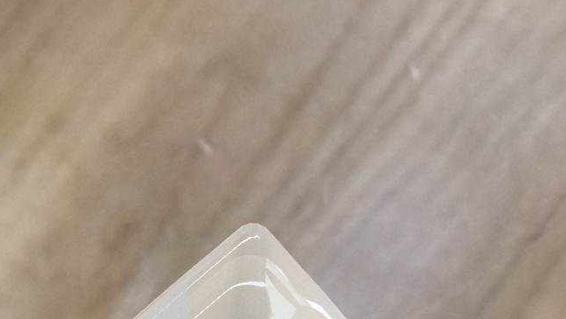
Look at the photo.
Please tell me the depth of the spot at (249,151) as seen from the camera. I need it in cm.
roughly 19.0 centimeters

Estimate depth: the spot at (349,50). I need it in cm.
roughly 18.9 centimeters

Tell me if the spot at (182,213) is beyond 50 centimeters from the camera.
no

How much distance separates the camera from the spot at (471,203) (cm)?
roughly 19.2 centimeters

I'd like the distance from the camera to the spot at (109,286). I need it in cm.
roughly 19.2 centimeters

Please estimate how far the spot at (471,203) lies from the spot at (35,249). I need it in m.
roughly 0.106 meters

